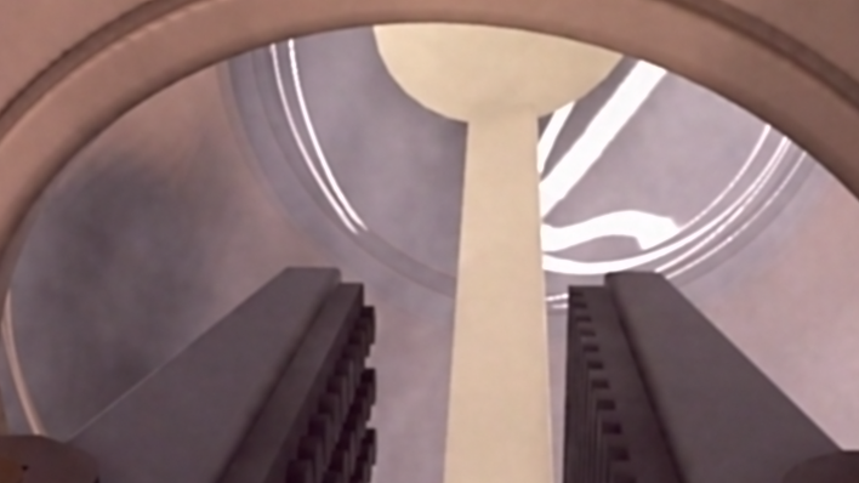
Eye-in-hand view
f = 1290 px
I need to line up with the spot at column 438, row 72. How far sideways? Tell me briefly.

My estimate is 0.004 metres to the left.

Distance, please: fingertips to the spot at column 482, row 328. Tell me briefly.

Around 0.013 metres to the spot at column 482, row 328.

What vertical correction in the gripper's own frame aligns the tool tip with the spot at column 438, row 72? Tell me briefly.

It's 0.026 metres up.

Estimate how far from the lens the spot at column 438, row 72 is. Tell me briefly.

Roughly 0.126 metres from the viewpoint.

